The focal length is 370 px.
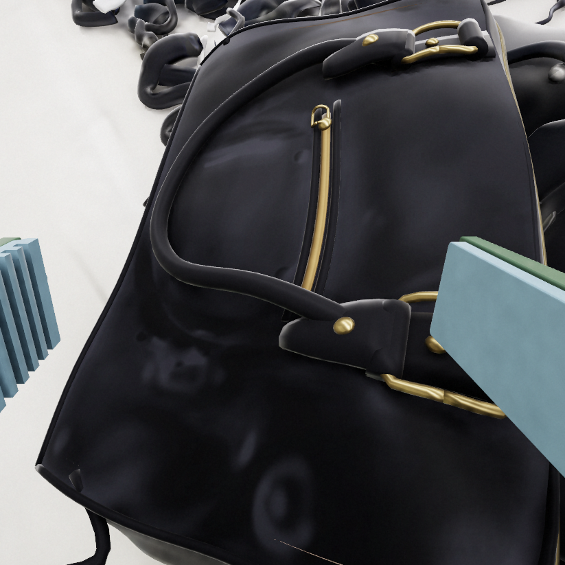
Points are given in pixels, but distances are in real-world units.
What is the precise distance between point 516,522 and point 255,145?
8.13 inches

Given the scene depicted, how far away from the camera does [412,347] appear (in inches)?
4.57

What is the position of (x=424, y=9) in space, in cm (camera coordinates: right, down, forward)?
(7.9, -15.4, 22.1)

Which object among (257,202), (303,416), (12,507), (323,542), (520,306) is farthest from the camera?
(12,507)

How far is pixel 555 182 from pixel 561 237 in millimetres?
34

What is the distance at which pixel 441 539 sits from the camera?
0.097 m

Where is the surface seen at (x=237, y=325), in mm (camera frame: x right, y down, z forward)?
(-22, 21, 177)

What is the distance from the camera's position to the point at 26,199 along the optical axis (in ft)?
1.239

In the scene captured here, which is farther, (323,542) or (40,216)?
(40,216)

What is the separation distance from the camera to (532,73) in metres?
0.221

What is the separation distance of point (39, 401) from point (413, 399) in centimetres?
29.1

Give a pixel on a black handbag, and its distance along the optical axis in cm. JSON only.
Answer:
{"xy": [263, 463], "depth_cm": 13.0}

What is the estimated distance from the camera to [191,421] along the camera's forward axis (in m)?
0.161

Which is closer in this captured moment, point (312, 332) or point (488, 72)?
point (312, 332)

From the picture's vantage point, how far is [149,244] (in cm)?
22.7

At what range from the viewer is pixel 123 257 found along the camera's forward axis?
347mm

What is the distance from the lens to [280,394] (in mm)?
141

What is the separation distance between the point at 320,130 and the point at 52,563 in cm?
31.6
